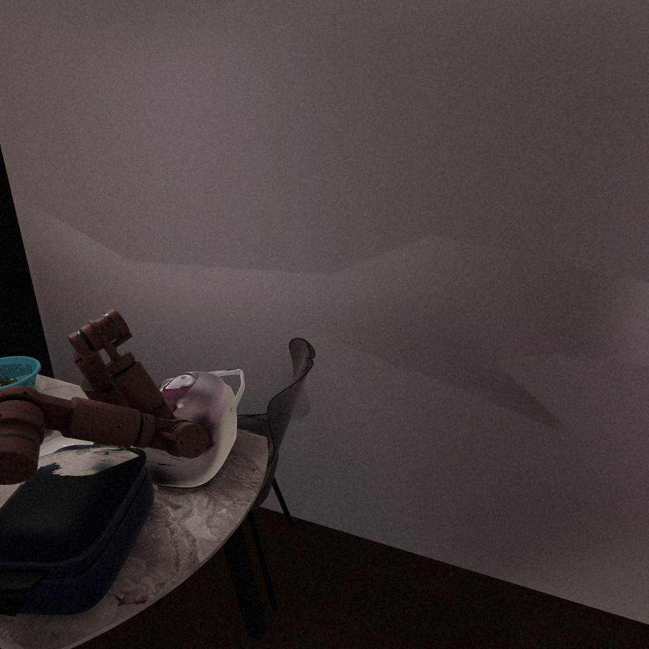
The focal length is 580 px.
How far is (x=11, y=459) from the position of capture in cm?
89.8

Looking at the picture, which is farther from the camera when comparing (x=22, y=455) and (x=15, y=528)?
(x=15, y=528)

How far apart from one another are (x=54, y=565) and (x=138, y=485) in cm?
28.9

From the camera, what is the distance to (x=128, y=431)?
3.512 ft

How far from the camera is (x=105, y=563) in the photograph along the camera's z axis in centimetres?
119.2

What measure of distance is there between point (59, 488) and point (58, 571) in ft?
0.627

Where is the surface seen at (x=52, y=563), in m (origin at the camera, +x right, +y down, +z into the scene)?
(-0.517, 0.455, 1.113)

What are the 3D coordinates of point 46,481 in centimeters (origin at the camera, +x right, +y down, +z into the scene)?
(-61.1, 34.6, 128.5)

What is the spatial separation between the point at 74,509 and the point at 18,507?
0.120m

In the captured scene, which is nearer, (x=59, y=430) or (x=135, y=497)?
(x=59, y=430)

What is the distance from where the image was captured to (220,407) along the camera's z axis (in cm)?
160.1

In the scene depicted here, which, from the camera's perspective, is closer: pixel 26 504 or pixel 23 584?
pixel 23 584

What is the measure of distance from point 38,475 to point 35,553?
23.5 cm

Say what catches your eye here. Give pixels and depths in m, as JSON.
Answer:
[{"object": "blue plastic colander", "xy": [35, 362], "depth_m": 2.077}]

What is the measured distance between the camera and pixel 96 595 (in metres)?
1.169

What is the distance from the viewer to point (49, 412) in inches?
39.96

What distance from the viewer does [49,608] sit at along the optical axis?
1148 mm

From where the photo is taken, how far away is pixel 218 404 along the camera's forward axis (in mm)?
1592
